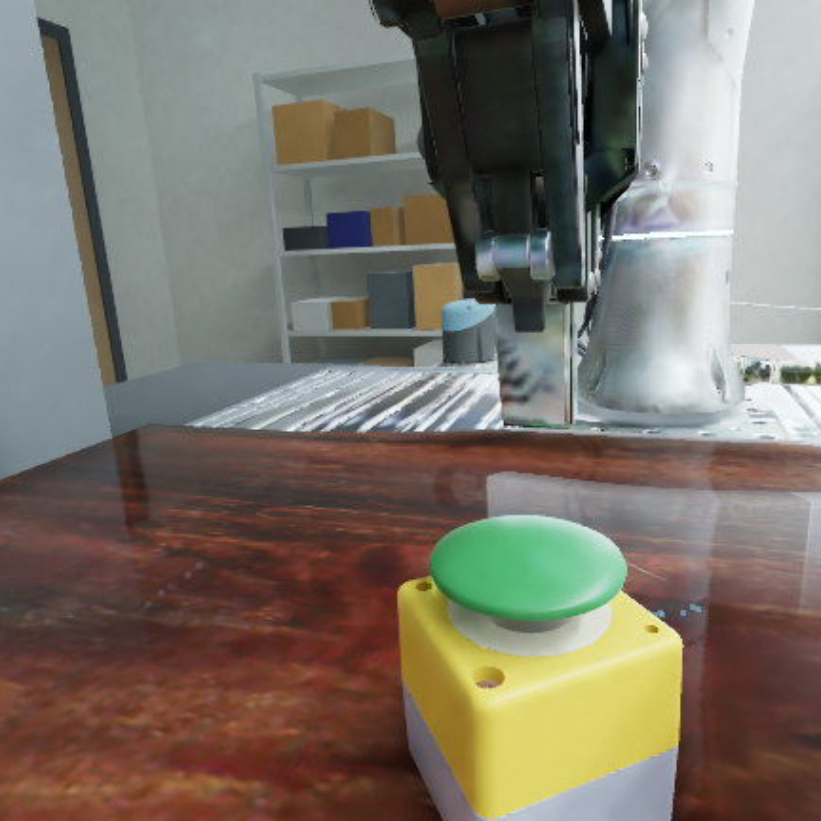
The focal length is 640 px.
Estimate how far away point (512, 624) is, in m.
0.191
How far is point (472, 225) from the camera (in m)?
0.144
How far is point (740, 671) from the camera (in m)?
0.272
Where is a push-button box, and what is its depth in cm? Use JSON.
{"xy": [586, 694], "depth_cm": 17.4}
